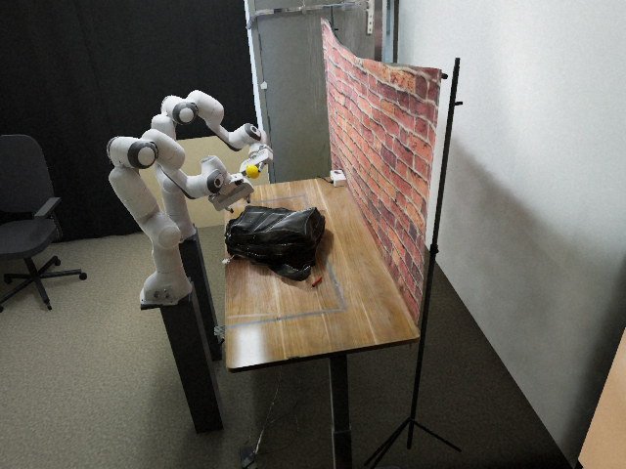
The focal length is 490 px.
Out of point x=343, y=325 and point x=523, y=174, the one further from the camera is point x=523, y=174.
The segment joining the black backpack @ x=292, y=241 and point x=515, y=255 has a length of 3.9 feet.
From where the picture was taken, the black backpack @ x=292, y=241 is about 7.2 feet away.
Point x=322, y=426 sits 8.4 feet from the camera.
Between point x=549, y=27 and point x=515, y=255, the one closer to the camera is point x=549, y=27.
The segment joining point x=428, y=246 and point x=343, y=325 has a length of 6.9 feet.
